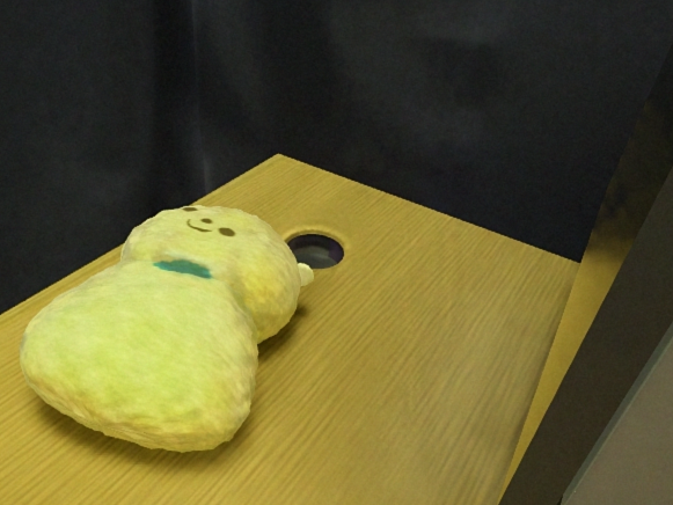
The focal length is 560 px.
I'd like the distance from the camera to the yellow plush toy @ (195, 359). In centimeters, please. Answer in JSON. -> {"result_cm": 30.8}
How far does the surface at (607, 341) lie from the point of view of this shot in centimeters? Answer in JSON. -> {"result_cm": 15.7}
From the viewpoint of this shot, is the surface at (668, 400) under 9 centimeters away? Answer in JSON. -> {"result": false}
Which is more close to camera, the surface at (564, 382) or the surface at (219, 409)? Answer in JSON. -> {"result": "surface at (564, 382)"}
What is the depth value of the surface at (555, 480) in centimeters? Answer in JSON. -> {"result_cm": 19.0}
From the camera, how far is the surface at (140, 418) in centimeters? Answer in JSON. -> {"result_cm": 30.0}
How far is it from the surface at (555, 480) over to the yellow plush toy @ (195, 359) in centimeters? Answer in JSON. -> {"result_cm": 19.3}
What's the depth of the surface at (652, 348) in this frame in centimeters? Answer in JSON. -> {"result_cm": 15.1}
